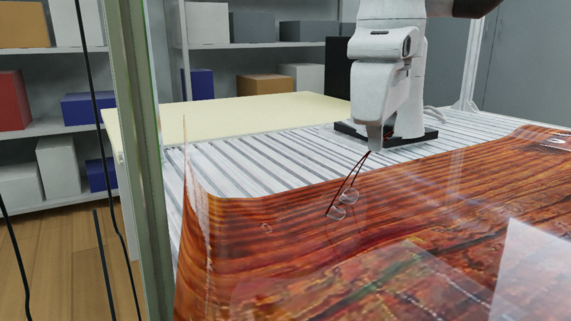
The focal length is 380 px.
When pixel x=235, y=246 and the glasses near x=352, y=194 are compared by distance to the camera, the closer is pixel x=235, y=246.
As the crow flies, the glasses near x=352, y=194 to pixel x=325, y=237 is 14 centimetres.
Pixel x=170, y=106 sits 163 centimetres from the camera.
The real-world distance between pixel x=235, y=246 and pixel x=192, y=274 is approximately 12 centimetres.
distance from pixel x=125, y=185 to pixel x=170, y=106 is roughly 40 centimetres
